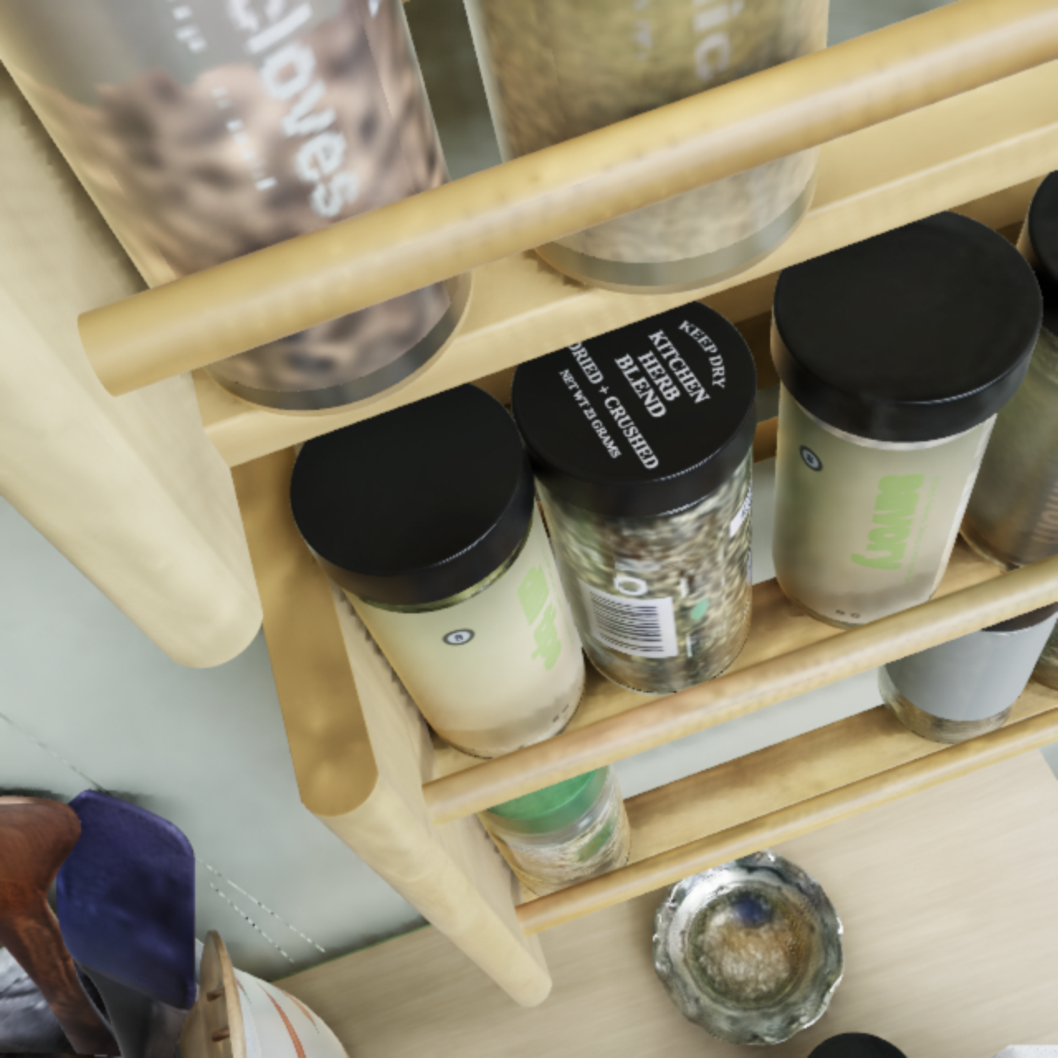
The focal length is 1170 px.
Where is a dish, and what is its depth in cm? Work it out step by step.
Pixel: (769, 931)
Edge pixels: (663, 985), (839, 920)
Size in the image = sqrt((839 - 663)**2 + (985 - 920)**2) = 188 px
Actual size ~ 9.0 cm
Distance from the camera = focal length * actual size / size in the image = 1170 * 9.0 / 188 = 56.0 cm
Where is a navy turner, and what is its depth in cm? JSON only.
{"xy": [118, 870], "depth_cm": 40.0}
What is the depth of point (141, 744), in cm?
37.6
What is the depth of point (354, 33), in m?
0.124
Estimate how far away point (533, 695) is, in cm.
27.5
